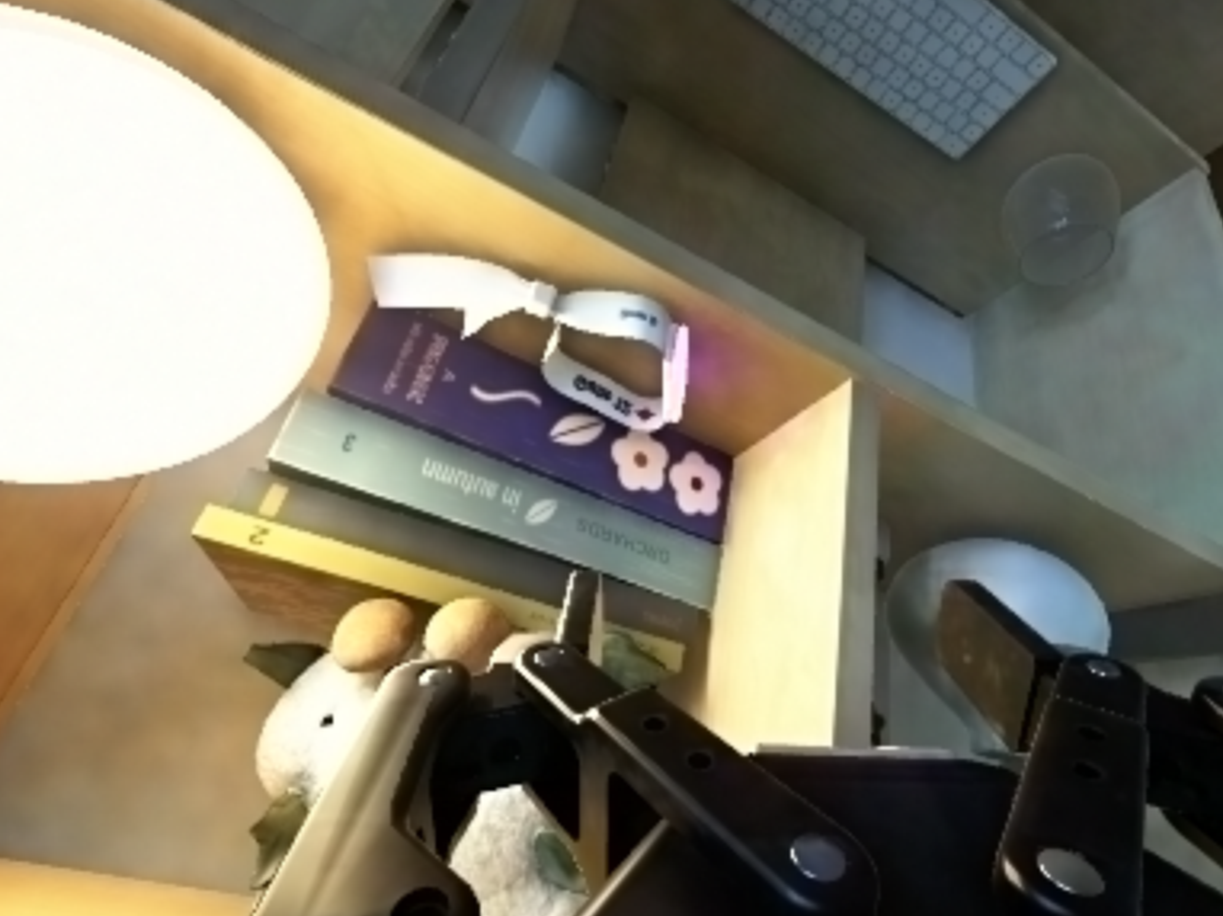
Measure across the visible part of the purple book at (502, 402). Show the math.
Actual size ≈ 19.2 cm
Endpoints: (349, 343), (729, 491)
Size in pixels = √((729 − 349)² + (491 − 343)²) = 408 px
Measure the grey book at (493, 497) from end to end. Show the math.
Actual size ≈ 20.4 cm
Endpoints: (282, 427), (720, 574)
Size in pixels = √((720 − 282)² + (574 − 427)²) = 462 px
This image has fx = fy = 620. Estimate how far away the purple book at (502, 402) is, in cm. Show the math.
Distance = focal length × actual size ÷ size in pixels = 620 × 19.2 ÷ 408 = 29.2 cm
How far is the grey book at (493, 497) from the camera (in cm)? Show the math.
Distance = focal length × actual size ÷ size in pixels = 620 × 20.4 ÷ 462 = 27.4 cm
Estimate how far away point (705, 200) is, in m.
0.633
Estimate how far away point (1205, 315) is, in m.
0.541
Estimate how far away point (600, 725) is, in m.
0.086
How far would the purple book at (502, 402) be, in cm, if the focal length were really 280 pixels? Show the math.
Distance = focal length × actual size ÷ size in pixels = 280 × 19.2 ÷ 408 = 13.2 cm
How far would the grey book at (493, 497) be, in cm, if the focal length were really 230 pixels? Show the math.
Distance = focal length × actual size ÷ size in pixels = 230 × 20.4 ÷ 462 = 10.2 cm
